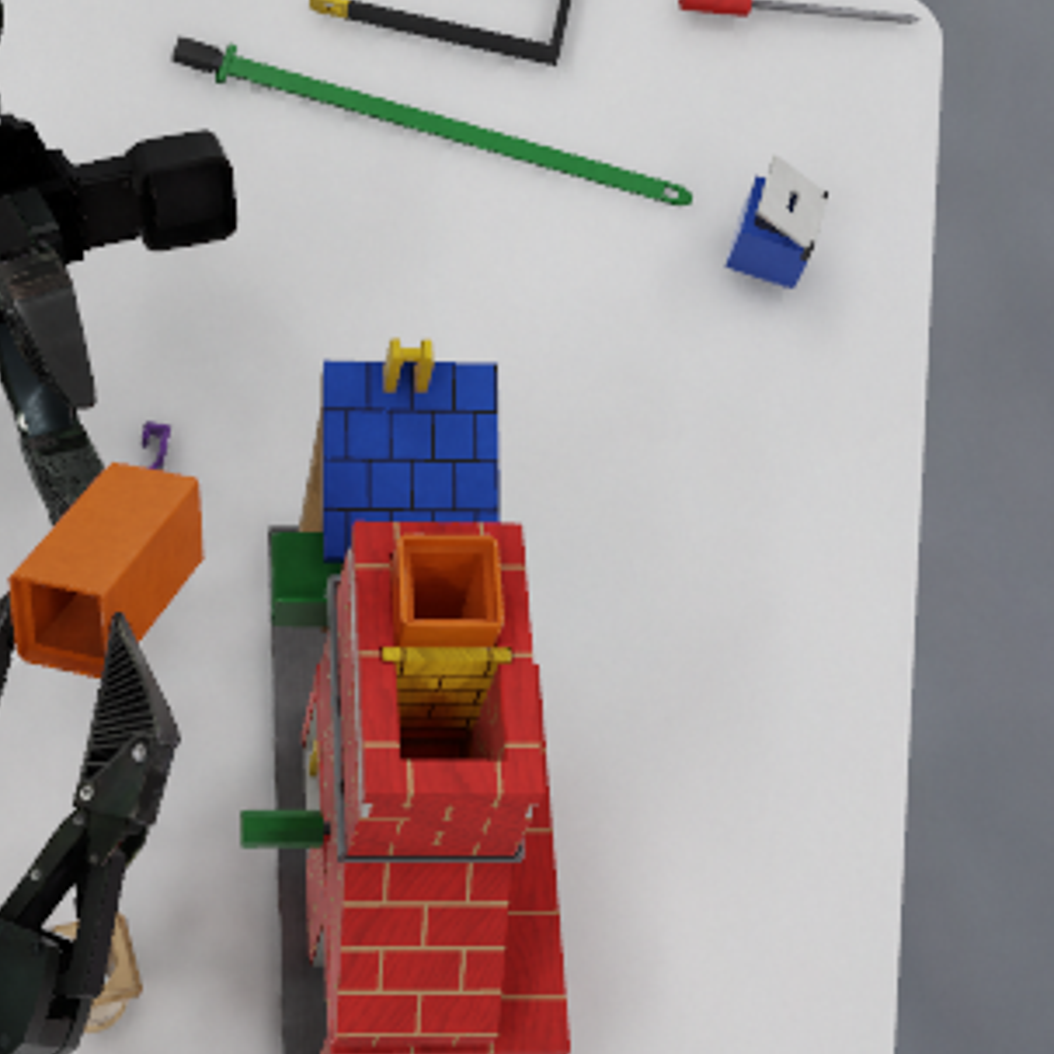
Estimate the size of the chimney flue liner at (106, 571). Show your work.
Physical span ≈ 10.2 cm
Edge pixels: (25, 664), (191, 476)
Apparent span = sqrt((191 - 25)^2 + (664 - 476)^2) = 251 px
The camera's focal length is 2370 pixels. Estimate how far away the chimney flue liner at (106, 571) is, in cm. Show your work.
Depth = focal length * physical span / apparent span = 2370 * 10.2 / 251 = 96.3 cm
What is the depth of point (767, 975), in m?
1.195
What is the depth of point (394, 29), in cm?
144.2
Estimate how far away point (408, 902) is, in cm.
102.3
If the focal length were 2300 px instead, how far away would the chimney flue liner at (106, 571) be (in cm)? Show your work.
Depth = focal length * physical span / apparent span = 2300 * 10.2 / 251 = 93.5 cm
